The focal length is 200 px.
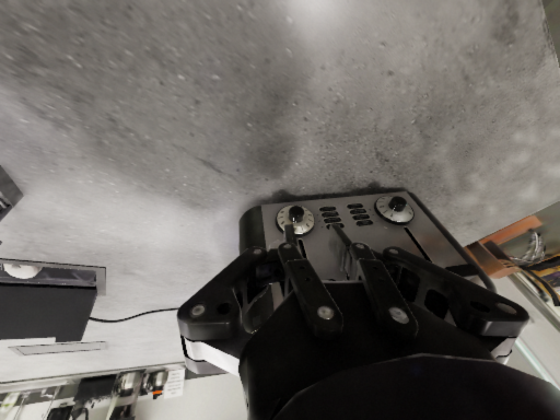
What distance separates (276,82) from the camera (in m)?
0.18

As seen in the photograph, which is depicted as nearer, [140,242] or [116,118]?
[116,118]

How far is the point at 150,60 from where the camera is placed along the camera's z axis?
15.3 cm

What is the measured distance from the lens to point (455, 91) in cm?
20.9

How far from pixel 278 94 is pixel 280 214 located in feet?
0.44

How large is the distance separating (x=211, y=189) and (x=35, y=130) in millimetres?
160

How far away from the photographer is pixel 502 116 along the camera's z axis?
0.24 m

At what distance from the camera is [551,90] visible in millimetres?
226

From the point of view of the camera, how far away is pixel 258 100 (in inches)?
7.33

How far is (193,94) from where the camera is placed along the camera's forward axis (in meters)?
0.17

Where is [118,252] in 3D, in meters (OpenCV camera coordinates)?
(-0.268, 0.070, 0.324)

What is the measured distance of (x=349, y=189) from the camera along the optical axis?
299 millimetres

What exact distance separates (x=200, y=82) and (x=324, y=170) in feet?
0.55

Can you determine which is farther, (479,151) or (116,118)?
(479,151)

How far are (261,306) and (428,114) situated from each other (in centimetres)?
27.9

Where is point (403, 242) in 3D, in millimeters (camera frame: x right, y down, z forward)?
(149, 39, 237)

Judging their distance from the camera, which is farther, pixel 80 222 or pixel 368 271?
pixel 80 222
